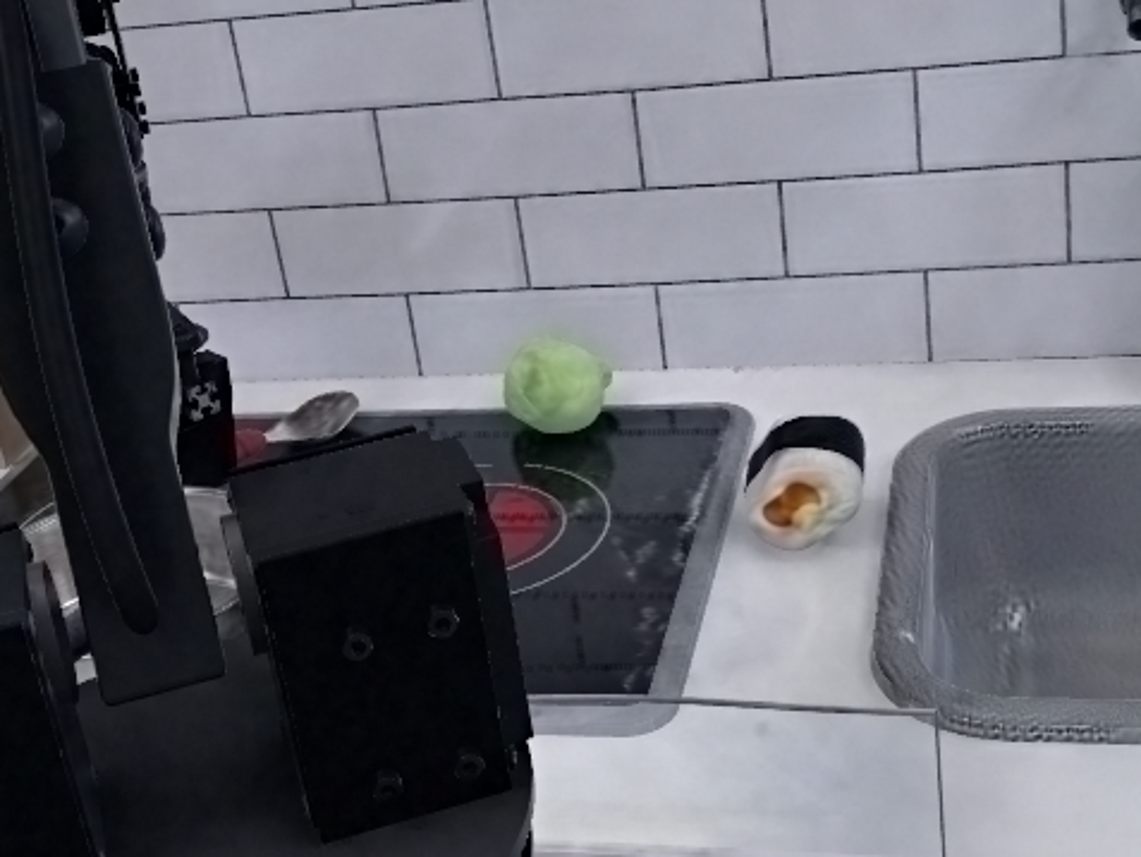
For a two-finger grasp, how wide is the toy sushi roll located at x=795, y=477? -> To grasp the toy sushi roll located at x=795, y=477, the gripper must open about 3.7 cm.
